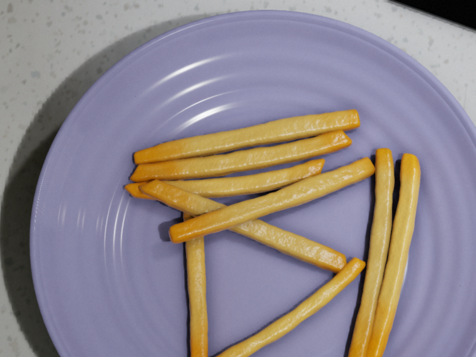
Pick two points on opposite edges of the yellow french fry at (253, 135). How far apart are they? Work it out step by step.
True size: about 9.6 cm
Opposite edges: (134, 157), (359, 116)
Apparent size = sqrt((359 - 134)^2 + (157 - 116)^2) = 229 px
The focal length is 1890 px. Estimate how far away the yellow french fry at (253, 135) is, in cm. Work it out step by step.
Depth = focal length * true size / apparent size = 1890 * 9.6 / 229 = 79.2 cm
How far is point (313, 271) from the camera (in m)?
0.79
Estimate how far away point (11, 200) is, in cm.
84.5
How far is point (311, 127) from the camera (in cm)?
79.7
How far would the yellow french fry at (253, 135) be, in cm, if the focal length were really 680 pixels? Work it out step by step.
Depth = focal length * true size / apparent size = 680 * 9.6 / 229 = 28.5 cm
